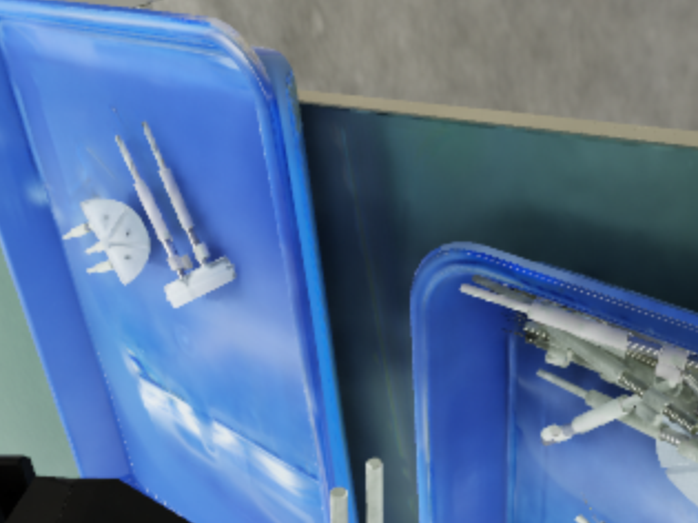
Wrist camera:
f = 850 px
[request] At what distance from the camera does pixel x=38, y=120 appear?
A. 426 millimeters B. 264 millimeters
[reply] A
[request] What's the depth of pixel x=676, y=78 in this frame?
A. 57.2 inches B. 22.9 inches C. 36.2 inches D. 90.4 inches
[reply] C
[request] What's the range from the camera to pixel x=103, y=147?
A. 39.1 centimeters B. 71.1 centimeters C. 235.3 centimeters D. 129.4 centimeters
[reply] A
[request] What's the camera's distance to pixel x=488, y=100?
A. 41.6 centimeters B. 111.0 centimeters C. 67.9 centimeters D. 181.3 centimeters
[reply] B
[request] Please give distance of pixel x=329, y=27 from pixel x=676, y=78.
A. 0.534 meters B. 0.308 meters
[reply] A
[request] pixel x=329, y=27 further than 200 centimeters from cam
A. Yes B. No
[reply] B
